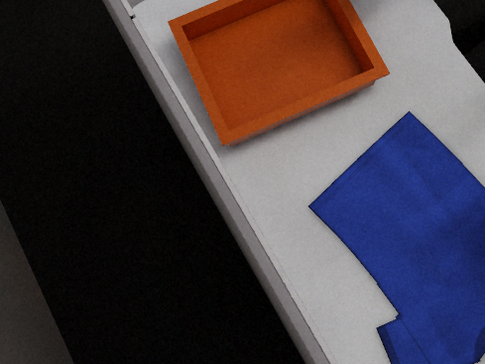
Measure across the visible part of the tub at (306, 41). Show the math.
Physical size ≈ 35.2 cm
Edge pixels: (195, 85), (357, 15)
Apparent size = √((357 - 195)² + (85 - 15)²) = 176 px
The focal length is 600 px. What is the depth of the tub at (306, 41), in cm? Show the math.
Depth = focal length × physical size / apparent size = 600 × 35.2 / 176 = 120.0 cm
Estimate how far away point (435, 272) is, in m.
1.119
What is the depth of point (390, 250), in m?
1.136
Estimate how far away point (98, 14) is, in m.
2.145
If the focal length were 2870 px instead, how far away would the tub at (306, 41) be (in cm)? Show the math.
Depth = focal length × physical size / apparent size = 2870 × 35.2 / 176 = 574.0 cm
